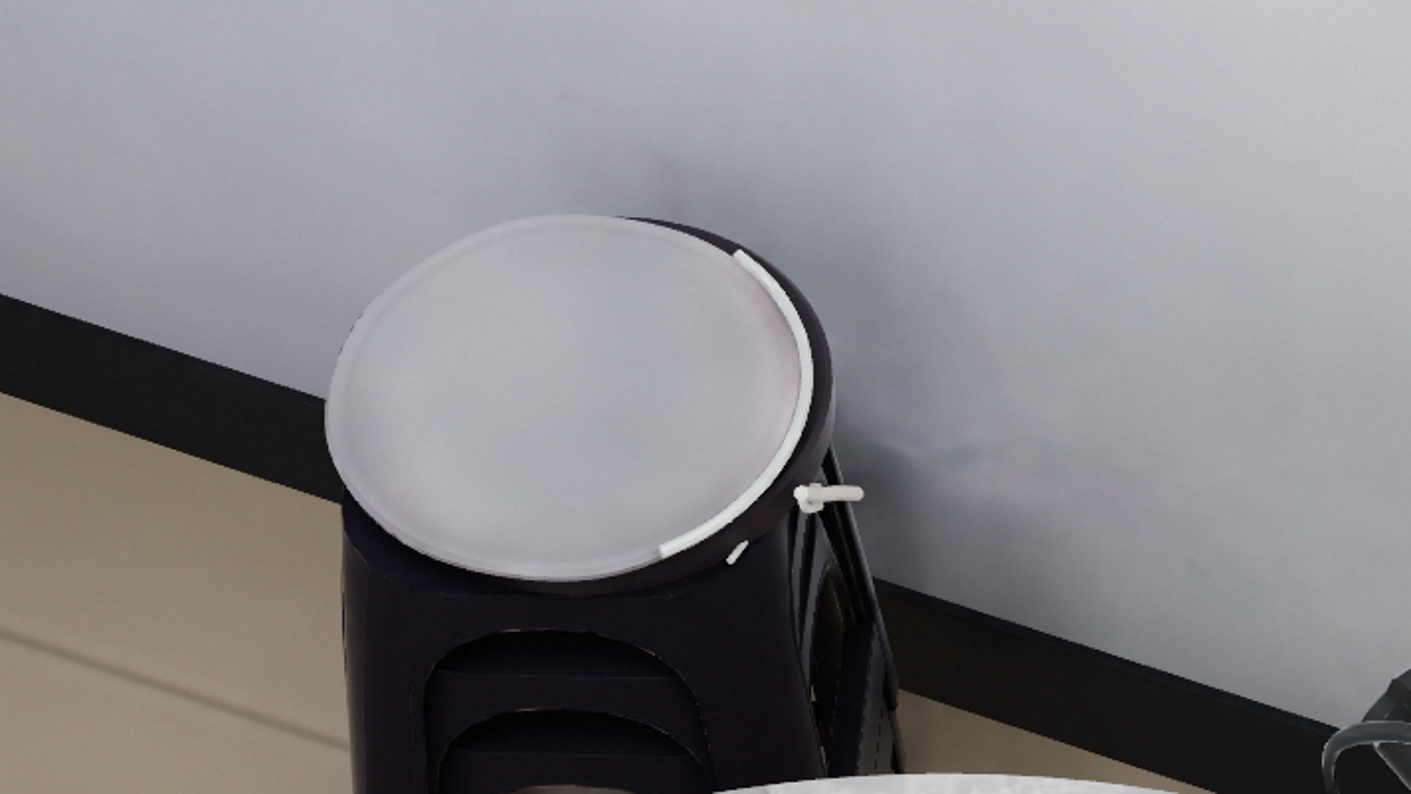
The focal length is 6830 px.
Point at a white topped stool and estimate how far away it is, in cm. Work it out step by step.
Location: (697, 565)
Edge pixels: (521, 218), (628, 791)
Size in the image = sqrt((628 - 521)^2 + (791 - 218)^2) = 583 px
True size: about 37.3 cm
Depth = focal length * true size / size in the image = 6830 * 37.3 / 583 = 437.0 cm
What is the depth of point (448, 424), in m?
4.276
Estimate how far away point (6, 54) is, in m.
4.826
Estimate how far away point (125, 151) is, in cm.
484.9
